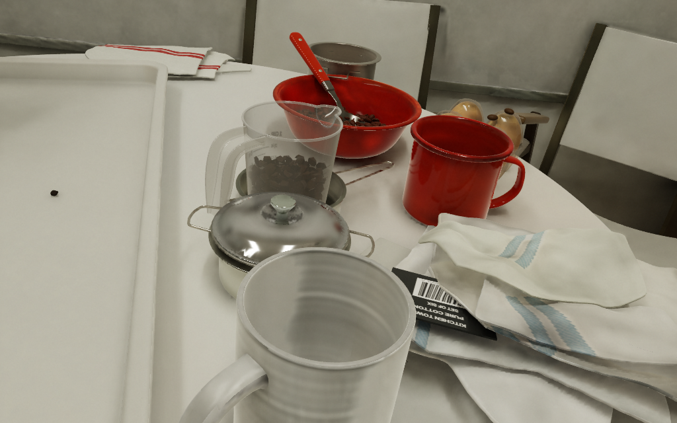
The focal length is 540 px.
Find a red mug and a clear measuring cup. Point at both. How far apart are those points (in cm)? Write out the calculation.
Red mug: at (439, 154), depth ~ 44.7 cm
Clear measuring cup: at (291, 153), depth ~ 41.9 cm
Offset in the image plane ~ 12.0 cm
Depth offset = 44.7 - 41.9 = 2.8 cm
Straight-line distance = sqrt(offset in the image plane**2 + depth offset**2) = sqrt(12.0**2 + 2.8**2) = 12.3 cm
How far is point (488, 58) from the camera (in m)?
1.377
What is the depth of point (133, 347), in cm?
29.4
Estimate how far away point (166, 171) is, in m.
0.523
